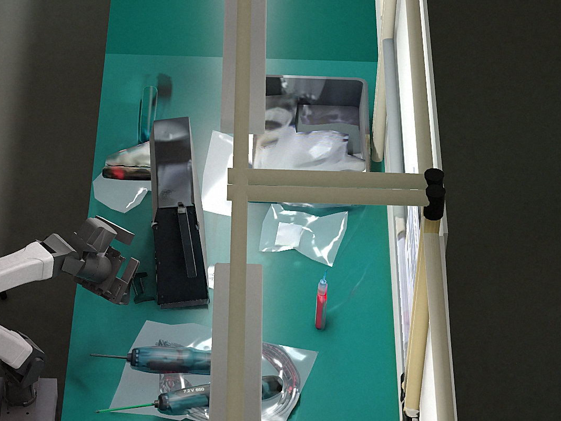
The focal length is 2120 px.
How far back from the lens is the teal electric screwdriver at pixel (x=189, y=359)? Close to 14.6 ft.
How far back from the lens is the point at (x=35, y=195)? Close to 20.7 ft.
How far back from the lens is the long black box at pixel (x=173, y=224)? Close to 14.8 ft.
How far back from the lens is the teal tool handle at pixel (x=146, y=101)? Close to 16.9 ft.
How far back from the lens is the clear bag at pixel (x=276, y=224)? Close to 15.9 ft.
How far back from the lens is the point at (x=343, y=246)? Close to 15.9 ft.
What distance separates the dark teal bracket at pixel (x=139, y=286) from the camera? 15.5 ft or so.
